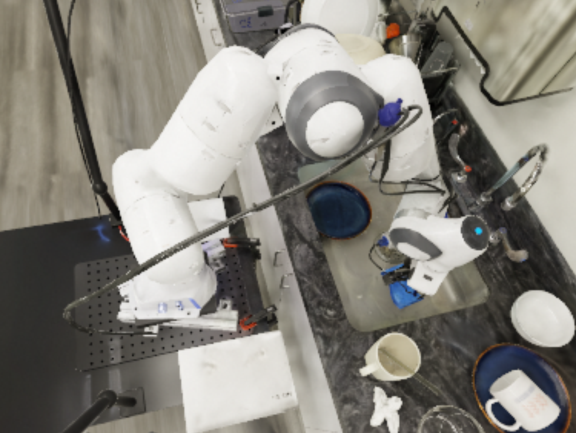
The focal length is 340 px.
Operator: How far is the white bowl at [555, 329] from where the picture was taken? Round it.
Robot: about 0.82 m
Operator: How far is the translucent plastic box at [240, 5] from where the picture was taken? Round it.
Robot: about 1.32 m
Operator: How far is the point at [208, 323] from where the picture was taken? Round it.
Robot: about 0.83 m
